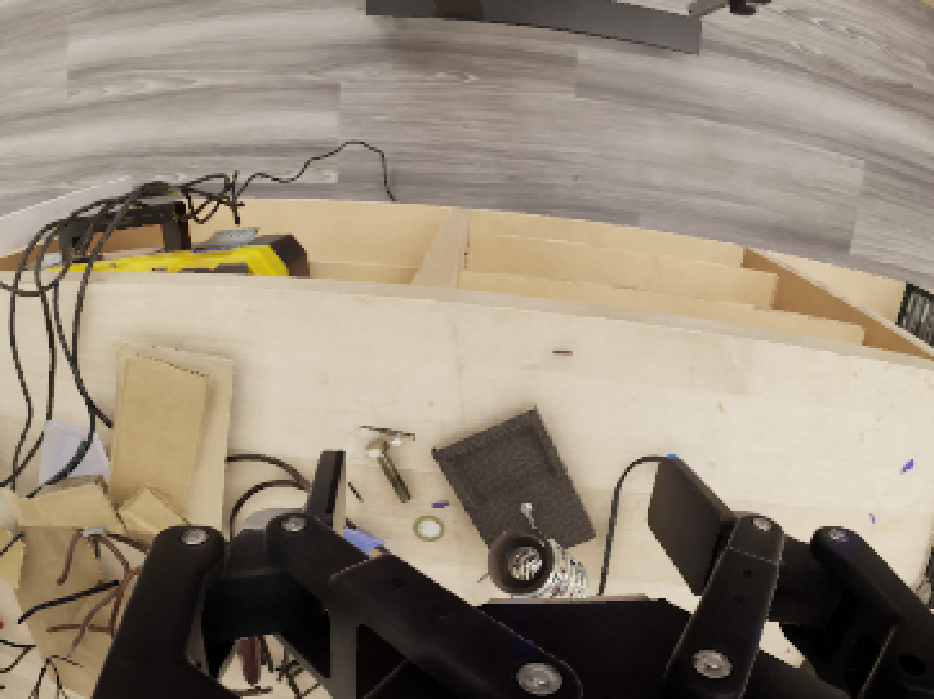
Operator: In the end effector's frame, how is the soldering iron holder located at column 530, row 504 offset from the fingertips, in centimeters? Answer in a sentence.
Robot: Measured from the fingertips in the end effector's frame, the soldering iron holder located at column 530, row 504 lies 7.3 centimeters right, 14.8 centimeters down and 24.2 centimeters forward.
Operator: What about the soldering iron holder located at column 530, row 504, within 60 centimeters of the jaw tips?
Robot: yes
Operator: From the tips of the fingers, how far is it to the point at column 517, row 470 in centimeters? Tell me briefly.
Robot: 28.4 centimeters.
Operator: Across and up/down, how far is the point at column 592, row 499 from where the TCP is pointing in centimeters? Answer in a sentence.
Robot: Move the gripper 12.7 centimeters right and 15.0 centimeters down.
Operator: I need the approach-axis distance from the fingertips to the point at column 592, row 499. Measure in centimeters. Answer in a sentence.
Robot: That'd be 25.2 centimeters.
